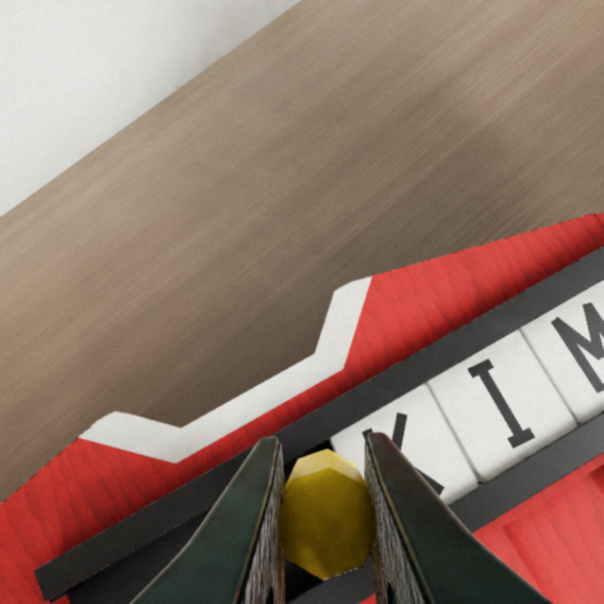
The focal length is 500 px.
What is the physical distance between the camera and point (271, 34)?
324mm

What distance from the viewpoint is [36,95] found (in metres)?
0.26

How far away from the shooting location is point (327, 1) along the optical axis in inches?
12.94

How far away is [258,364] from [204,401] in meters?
0.03

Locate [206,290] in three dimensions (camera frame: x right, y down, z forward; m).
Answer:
(-0.053, -0.007, 0.276)

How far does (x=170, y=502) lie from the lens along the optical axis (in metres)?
0.13

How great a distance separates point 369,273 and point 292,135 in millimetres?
99

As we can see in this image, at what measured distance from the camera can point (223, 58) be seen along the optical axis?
320 mm

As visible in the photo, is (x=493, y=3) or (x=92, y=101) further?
(x=493, y=3)

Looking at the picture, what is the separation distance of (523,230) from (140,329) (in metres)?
0.22

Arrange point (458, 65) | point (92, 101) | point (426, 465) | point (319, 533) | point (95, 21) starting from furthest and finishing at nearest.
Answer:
point (458, 65) > point (92, 101) > point (95, 21) > point (426, 465) > point (319, 533)

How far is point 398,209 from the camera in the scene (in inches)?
11.15

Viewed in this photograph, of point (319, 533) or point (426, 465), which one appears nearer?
point (319, 533)

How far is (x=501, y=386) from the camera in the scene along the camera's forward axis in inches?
5.19

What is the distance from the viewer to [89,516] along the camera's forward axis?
136 mm

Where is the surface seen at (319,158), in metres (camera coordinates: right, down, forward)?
(0.010, -0.086, 0.296)

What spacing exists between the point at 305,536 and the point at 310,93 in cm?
28.4

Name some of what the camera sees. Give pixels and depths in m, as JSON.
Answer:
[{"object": "peg", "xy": [317, 506], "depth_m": 0.080}]
